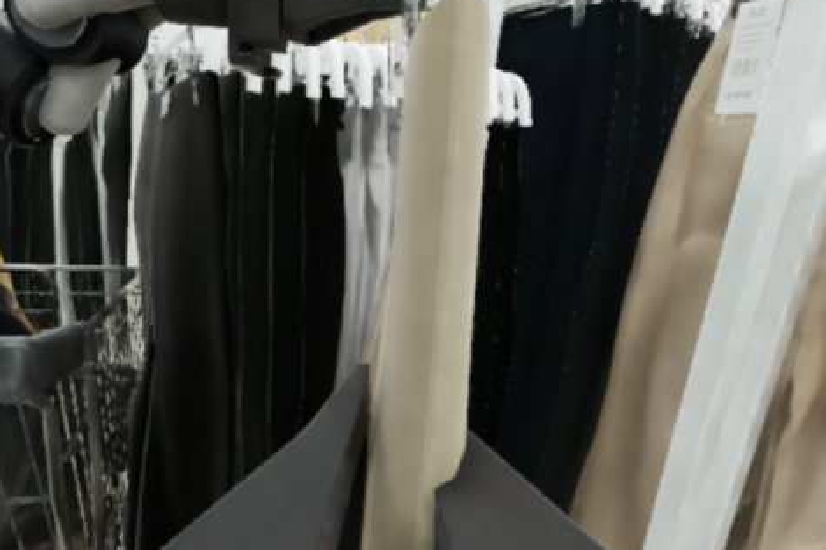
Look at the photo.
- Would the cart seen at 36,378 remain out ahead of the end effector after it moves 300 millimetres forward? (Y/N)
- N.
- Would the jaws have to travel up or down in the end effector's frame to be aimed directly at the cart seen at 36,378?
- It's down.
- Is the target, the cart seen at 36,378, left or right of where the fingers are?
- Pretty sure it's left.
